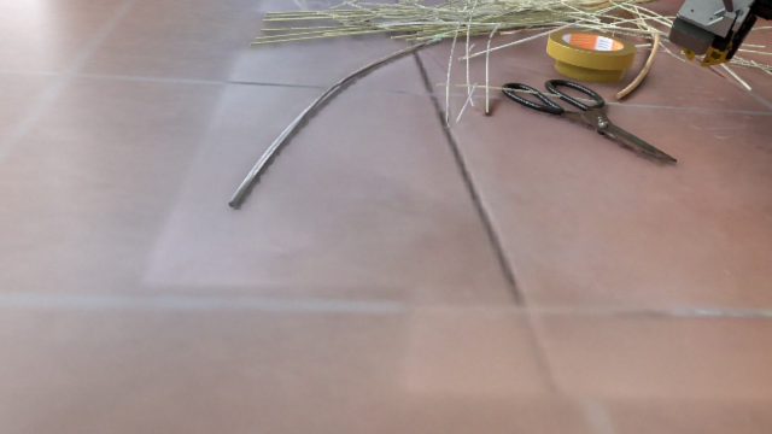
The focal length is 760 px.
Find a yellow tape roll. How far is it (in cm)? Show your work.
Position in the image: (606, 52)
Opposite edges: (547, 41), (634, 58)
Apparent span = sqrt((634 - 547)^2 + (58 - 41)^2) = 89 px
Real span: about 10.6 cm
Distance from the camera = focal length * real span / apparent span = 760 * 10.6 / 89 = 90.5 cm
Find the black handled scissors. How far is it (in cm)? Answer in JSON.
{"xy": [592, 121], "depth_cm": 78.3}
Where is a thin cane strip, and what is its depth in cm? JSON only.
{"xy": [292, 125], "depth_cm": 70.6}
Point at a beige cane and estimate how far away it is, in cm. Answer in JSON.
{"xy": [625, 91], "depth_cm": 88.8}
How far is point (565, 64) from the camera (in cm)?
94.1
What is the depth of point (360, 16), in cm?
107.0
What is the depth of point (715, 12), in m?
0.75
